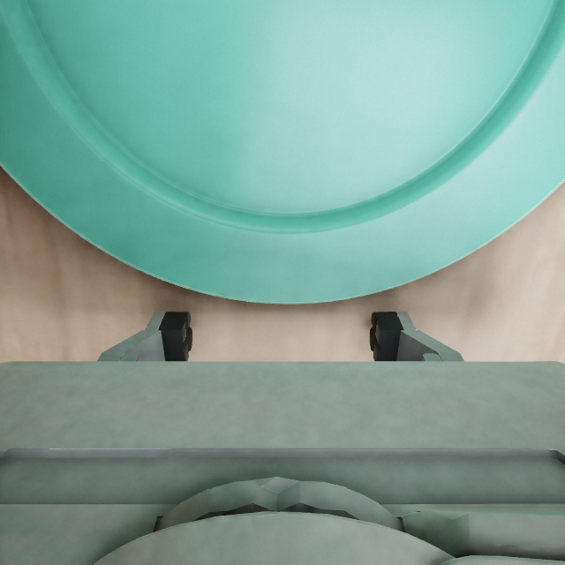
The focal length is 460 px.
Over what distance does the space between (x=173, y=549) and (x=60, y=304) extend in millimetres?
162

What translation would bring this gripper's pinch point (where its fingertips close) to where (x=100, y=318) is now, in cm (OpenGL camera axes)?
(-8.2, 0.2, -0.7)

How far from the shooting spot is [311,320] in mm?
208

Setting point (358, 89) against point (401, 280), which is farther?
point (401, 280)

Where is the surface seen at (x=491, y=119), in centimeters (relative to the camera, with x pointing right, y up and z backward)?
(7.3, 5.7, -16.2)

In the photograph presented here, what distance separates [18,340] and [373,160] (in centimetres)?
17.8

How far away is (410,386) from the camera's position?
0.14 metres

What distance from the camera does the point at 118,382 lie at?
5.46 inches

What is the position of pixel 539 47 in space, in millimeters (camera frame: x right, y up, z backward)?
(85, 77, -151)

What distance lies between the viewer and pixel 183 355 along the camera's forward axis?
7.35 inches

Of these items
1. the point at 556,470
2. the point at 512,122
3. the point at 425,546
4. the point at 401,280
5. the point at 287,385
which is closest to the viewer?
the point at 425,546

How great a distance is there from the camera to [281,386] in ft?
0.45

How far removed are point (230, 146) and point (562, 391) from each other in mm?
134

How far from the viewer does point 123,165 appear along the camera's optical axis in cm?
16.7

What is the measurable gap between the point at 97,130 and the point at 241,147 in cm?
5.2

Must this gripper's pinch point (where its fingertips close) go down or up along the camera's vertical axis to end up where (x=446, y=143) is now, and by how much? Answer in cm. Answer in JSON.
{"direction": "up", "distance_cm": 6.8}

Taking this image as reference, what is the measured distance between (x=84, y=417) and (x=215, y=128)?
105 mm

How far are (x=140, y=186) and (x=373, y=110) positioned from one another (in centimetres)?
8.8

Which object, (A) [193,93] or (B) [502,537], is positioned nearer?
(B) [502,537]

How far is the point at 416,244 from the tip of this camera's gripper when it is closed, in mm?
66

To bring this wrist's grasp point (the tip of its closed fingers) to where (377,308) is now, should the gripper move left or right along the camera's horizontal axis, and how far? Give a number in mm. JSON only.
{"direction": "right", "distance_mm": 43}

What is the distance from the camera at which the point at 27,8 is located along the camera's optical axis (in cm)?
14.8

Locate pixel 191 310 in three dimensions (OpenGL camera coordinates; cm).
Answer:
(-4.1, -1.2, -20.6)

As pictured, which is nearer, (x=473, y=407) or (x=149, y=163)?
(x=473, y=407)

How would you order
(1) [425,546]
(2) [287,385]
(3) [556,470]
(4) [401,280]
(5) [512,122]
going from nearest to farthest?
(1) [425,546] < (3) [556,470] < (2) [287,385] < (5) [512,122] < (4) [401,280]

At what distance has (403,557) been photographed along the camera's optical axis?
0.07m

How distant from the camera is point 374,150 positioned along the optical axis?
0.552 feet
